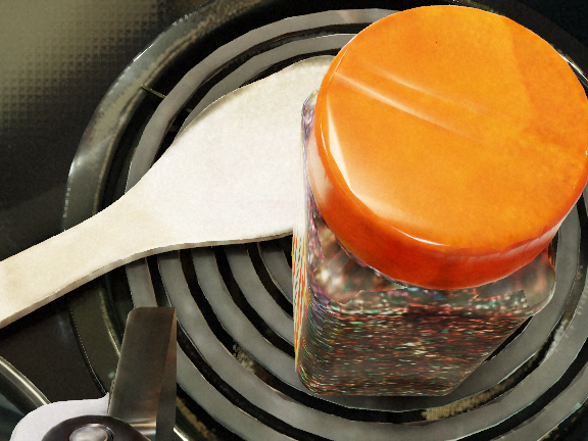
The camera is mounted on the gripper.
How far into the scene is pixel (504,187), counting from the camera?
approximately 17.6 cm
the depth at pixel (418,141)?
approximately 17.9 cm
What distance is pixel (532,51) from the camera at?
approximately 18.7 cm
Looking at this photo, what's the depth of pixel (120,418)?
approximately 11.6 cm
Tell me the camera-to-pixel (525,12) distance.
approximately 37.9 cm
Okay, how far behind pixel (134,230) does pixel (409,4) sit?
approximately 6.8 cm
